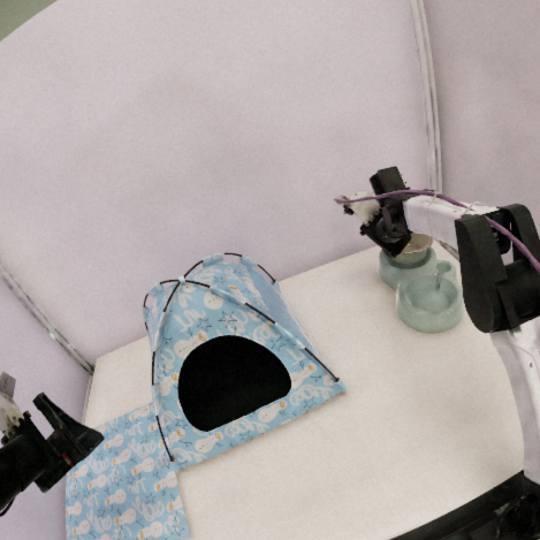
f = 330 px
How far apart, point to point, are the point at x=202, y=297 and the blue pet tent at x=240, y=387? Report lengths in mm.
235

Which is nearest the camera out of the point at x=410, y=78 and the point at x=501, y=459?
point at x=501, y=459

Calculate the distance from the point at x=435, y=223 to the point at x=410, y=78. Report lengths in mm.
535

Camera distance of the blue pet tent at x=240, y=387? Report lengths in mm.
665

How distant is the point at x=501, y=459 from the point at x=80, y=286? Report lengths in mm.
1058

